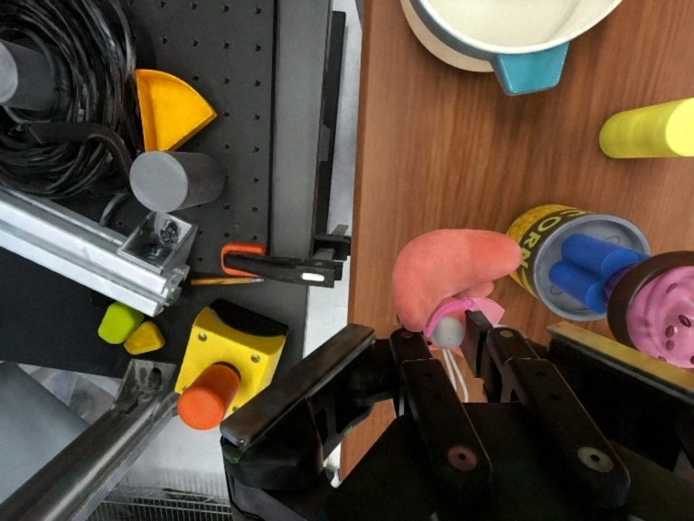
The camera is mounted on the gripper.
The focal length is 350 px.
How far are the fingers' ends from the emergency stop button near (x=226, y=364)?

Approx. 201 millimeters.

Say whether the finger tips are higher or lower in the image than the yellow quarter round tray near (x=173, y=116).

Lower.

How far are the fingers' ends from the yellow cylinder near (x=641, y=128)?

Approx. 167 millimeters.

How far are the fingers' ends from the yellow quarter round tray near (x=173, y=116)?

Approx. 261 millimeters.

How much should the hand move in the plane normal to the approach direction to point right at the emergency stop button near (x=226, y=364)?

Left 149 millimeters / down 96 millimeters.

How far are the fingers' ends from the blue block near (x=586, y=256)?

Approx. 93 millimeters.

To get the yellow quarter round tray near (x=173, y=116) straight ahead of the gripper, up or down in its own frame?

Up.

